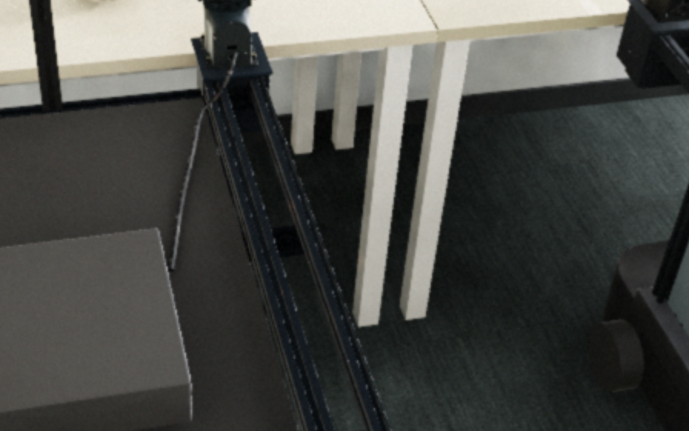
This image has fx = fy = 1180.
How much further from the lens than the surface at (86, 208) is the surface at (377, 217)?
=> 0.69m
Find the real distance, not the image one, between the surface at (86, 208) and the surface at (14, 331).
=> 0.30m
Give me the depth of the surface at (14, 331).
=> 1.34m
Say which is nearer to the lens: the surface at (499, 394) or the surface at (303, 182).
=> the surface at (499, 394)
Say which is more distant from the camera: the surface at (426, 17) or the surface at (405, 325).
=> the surface at (405, 325)
